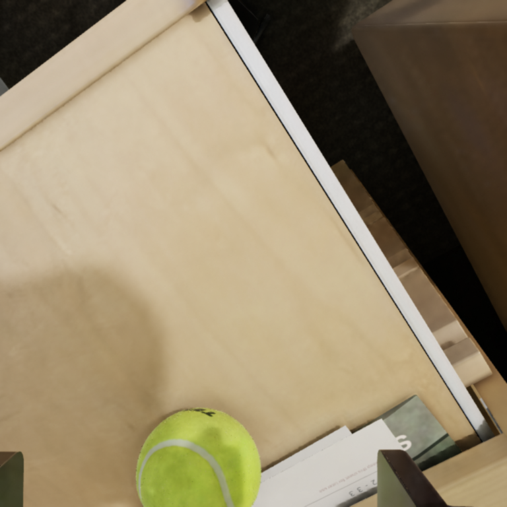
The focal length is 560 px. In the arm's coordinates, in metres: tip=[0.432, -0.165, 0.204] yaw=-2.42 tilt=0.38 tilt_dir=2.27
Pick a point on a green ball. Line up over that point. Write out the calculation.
Green ball: pixel (175, 465)
Where the gripper would land: (231, 256)
Gap right in the image: about -0.026 m
Gap up in the image: about -0.089 m
Image right, in the arm's axes = (cos(yaw), sin(yaw)) = (cos(-2.42), sin(-2.42)) = (-0.751, -0.661)
Image up, in the arm's axes = (-sin(yaw), cos(yaw)) = (0.661, -0.751)
Move = gap right * image right + gap up * image up = -0.026 * (-0.751, -0.661) + (-0.089) * (0.661, -0.751) = (-0.039, 0.084) m
Goal = tip + move = (0.432, -0.165) + (-0.039, 0.084) = (0.393, -0.081) m
Distance to move = sqrt((-0.039)^2 + 0.084^2) = 0.093 m
Lined up already (within 0.02 m)? 0.093 >= 0.02, so no
